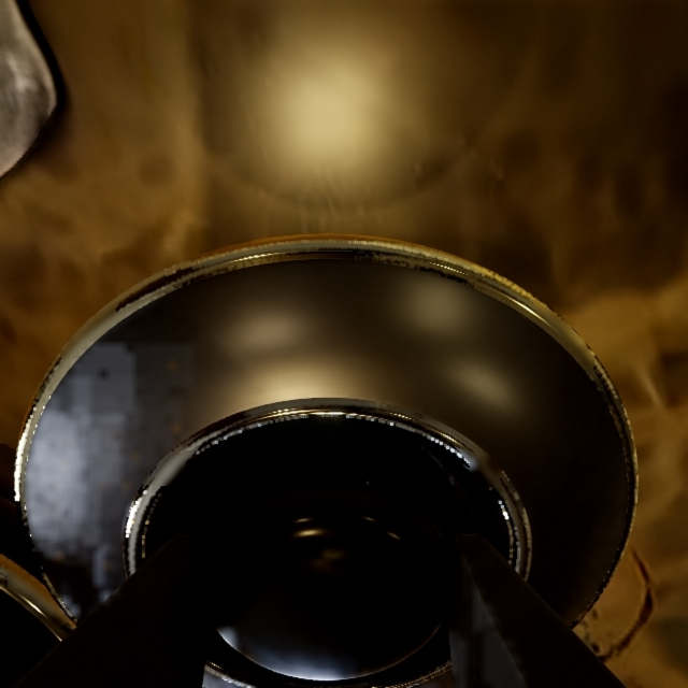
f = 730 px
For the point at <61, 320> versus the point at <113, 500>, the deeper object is the point at <61, 320>.
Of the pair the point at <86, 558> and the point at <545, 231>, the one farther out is the point at <545, 231>.
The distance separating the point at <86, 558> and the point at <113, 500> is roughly 11 millimeters.
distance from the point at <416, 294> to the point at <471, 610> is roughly 32 millimeters
